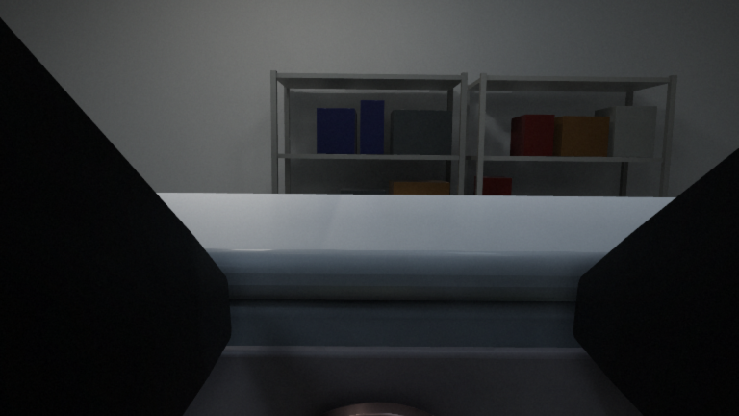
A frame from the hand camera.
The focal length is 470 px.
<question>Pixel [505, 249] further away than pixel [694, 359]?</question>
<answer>Yep.</answer>
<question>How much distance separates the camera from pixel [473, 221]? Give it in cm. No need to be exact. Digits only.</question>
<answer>14</answer>
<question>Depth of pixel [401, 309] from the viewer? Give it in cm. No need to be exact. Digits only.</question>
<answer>10</answer>
